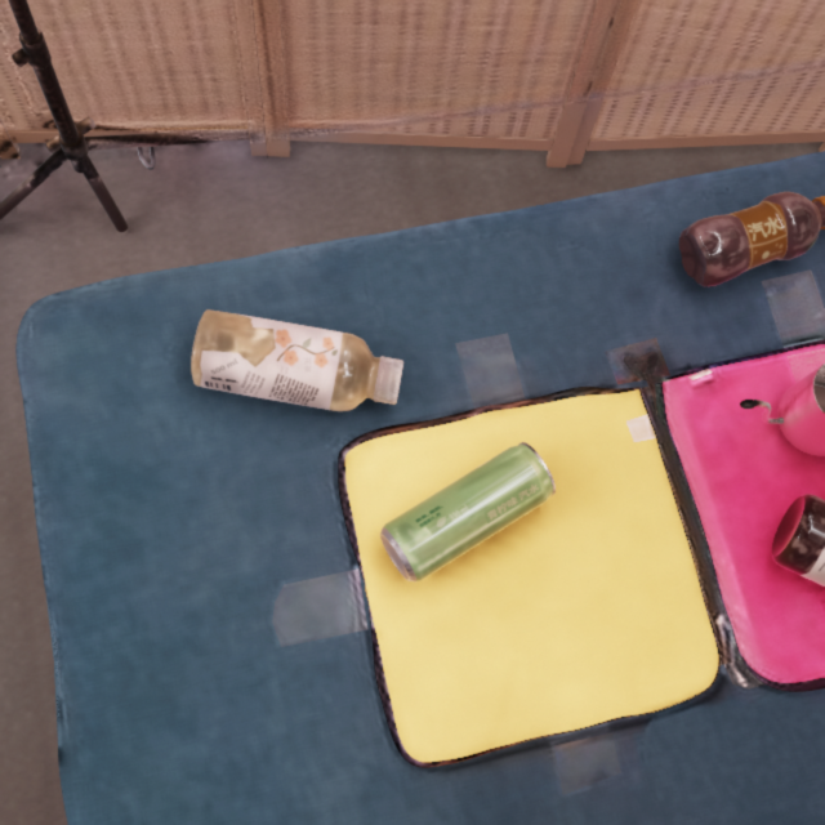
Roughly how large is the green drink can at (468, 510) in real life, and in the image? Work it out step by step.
Actual size ≈ 15.4 cm
Edge pixels: (392, 559), (545, 463)
Apparent size = √((545 - 392)² + (559 - 463)²) = 181 px
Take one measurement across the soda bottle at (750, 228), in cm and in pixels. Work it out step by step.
Actual size ≈ 5.4 cm
Edge pixels: (744, 209), (763, 264)
Apparent size = √((763 - 744)² + (264 - 209)²) = 58 px
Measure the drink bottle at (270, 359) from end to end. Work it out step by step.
Actual size ≈ 15.8 cm
Edge pixels: (193, 346), (376, 378)
Apparent size = √((376 - 193)² + (378 - 346)²) = 186 px
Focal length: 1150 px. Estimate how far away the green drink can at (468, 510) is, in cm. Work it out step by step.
Distance from the camera = focal length · actual size / apparent size = 1150 · 15.4 / 181 = 97.8 cm
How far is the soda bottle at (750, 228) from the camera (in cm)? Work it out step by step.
Distance from the camera = focal length · actual size / apparent size = 1150 · 5.4 / 58 = 107.1 cm
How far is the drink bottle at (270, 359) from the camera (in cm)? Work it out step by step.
Distance from the camera = focal length · actual size / apparent size = 1150 · 15.8 / 186 = 97.7 cm
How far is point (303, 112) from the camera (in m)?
1.828
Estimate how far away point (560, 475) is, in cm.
103.0
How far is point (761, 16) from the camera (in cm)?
162.6
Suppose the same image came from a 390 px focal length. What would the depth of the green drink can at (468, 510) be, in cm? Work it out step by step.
Distance from the camera = focal length · actual size / apparent size = 390 · 15.4 / 181 = 33.2 cm
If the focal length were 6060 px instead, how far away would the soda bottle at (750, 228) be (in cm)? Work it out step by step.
Distance from the camera = focal length · actual size / apparent size = 6060 · 5.4 / 58 = 564.2 cm
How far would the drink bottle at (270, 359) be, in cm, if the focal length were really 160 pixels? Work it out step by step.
Distance from the camera = focal length · actual size / apparent size = 160 · 15.8 / 186 = 13.6 cm
